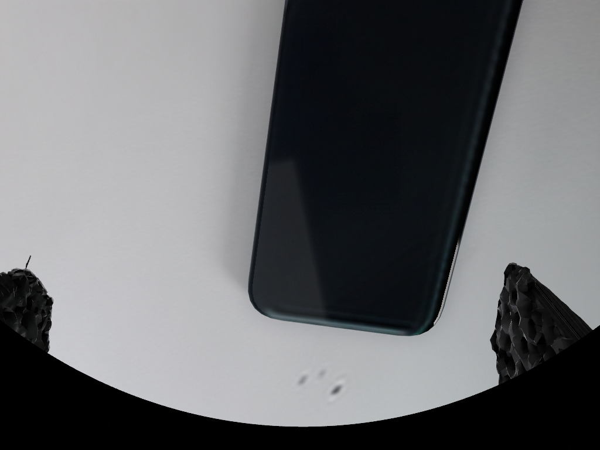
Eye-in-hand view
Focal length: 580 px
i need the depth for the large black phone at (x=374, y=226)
Roughly 22.4 cm.

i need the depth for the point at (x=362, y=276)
Roughly 23.1 cm.

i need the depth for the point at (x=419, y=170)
Roughly 21.7 cm.

